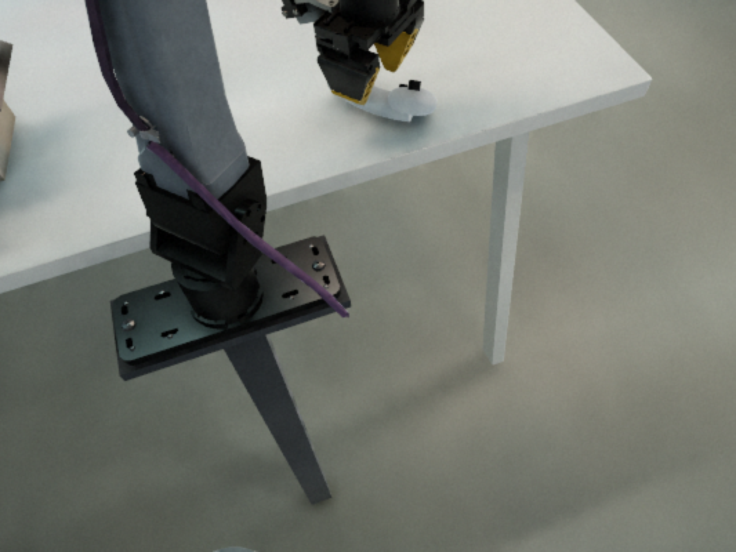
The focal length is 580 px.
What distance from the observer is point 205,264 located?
1.503 feet

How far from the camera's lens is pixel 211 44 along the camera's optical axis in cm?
35.1

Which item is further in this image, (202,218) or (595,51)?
(595,51)

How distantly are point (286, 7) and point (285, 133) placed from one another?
13.0 centimetres

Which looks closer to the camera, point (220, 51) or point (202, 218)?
point (202, 218)

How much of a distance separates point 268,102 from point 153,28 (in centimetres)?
39.0

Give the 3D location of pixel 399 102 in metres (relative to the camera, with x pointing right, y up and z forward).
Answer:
(0.034, 0.185, 0.625)

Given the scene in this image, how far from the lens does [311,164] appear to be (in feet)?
2.078

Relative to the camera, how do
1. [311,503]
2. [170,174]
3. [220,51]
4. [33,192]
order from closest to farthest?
[170,174]
[33,192]
[220,51]
[311,503]

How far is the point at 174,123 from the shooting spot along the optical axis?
35.4 cm

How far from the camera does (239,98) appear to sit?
69.7cm

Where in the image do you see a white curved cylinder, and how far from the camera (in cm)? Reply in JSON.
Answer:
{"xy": [417, 100], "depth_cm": 62.0}

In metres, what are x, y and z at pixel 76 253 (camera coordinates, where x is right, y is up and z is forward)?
(-0.292, 0.023, 0.582)

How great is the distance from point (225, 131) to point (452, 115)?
34.5 centimetres

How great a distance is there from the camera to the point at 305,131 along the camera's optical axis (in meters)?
0.661

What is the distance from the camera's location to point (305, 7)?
596 millimetres

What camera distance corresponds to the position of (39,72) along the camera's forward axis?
2.431 feet

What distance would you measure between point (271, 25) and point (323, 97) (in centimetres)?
16.4
